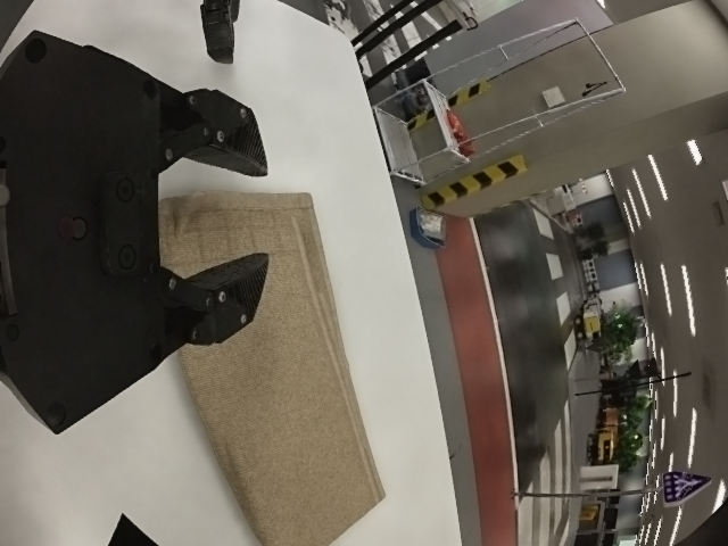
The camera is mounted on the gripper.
Input: how far do I still have to push forward to be even with pixel (220, 47)
Report lengths in centimetres. Round it.
Output: 6
Input: how far do I still have to push forward to be even with pixel (151, 54)
Report lengths in centimetres. Round it.
Output: 7
Input: how far do I still have to push forward to be even with pixel (365, 212)
Report lengths in centimetres. Round it.
Output: 28
Input: left/right distance from the fingertips to pixel (151, 54)
Report lengths in centimetres. Round it. Use signs: + is right.
Output: -20
Input: For alignment with pixel (365, 212), how should the TCP move sideways and vertically in the tool frame? Report lengths in centimetres. Round it. Positive means right and down.
Output: 4, 0
Input: How big a vertical shift, in the end effector's frame, aims the gripper at pixel (220, 47)? Report lengths in centimetres. Round it. Use signs: + is down.
Output: -17
Input: Lateral offset direction of pixel (220, 47) relative to the TCP: left or right?
Output: left
